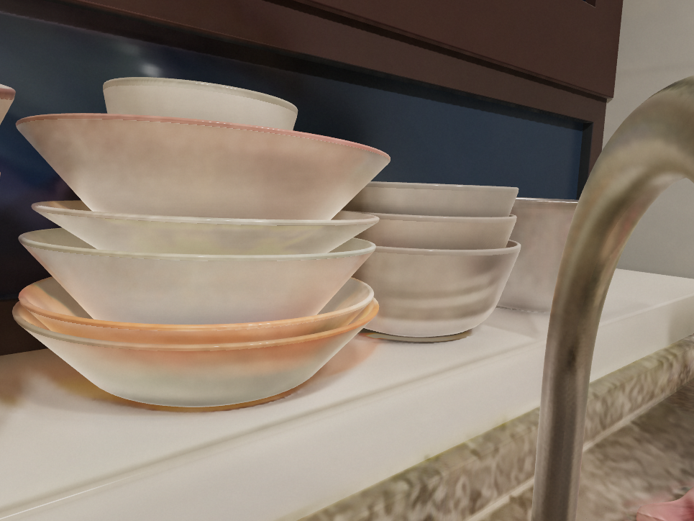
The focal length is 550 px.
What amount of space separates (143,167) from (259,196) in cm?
5.2

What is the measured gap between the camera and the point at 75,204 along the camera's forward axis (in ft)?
1.084

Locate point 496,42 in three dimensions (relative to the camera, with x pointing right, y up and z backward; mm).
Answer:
(173, 253, -634)

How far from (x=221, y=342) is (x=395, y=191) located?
18.4 cm

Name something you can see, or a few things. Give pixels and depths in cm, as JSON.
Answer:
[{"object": "slim metal faucet", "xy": [651, 149], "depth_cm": 5.2}]

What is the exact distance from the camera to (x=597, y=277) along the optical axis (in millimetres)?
100

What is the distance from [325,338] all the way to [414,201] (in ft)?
0.498

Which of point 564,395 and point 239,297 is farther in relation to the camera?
point 239,297

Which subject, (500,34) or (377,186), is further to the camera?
(500,34)

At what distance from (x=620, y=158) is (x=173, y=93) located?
0.754 feet

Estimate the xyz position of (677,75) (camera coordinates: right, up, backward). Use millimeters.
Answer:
(477, 267, -792)

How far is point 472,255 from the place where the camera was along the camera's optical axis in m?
0.373

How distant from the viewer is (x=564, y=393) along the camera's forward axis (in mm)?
118

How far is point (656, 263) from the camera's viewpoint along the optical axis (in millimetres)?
829

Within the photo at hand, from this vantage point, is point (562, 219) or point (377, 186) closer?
point (377, 186)

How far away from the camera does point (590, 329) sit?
0.367ft

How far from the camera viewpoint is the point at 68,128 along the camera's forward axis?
0.766 feet

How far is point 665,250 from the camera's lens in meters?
0.819
